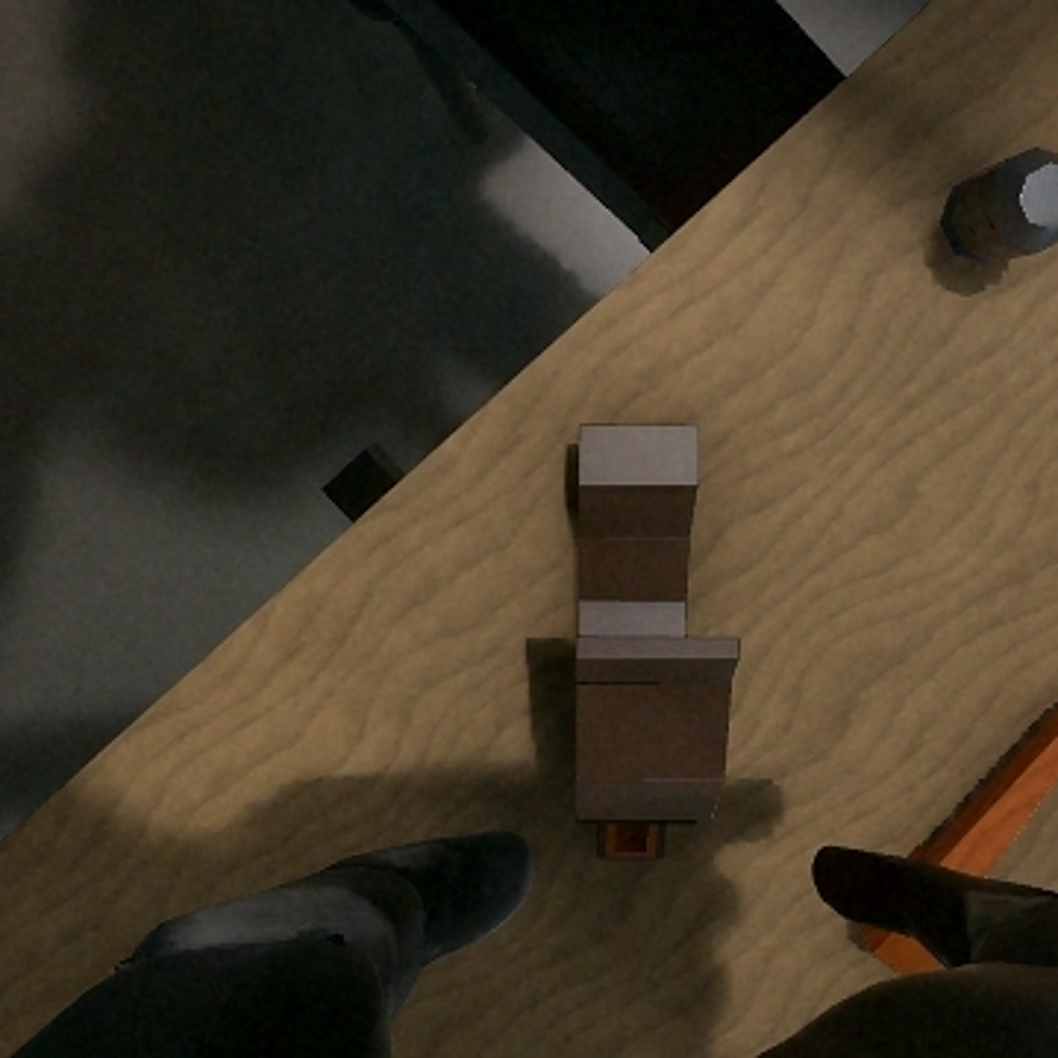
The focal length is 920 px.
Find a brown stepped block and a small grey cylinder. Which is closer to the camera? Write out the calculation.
Brown stepped block: at (627, 586), depth ≈ 18.5 cm
Small grey cylinder: at (1044, 186), depth ≈ 15.1 cm
Compare the depths: 15.1 < 18.5
Closer to the camera: small grey cylinder
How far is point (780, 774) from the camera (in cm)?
20.0
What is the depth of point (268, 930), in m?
0.09
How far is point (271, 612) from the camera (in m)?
0.19
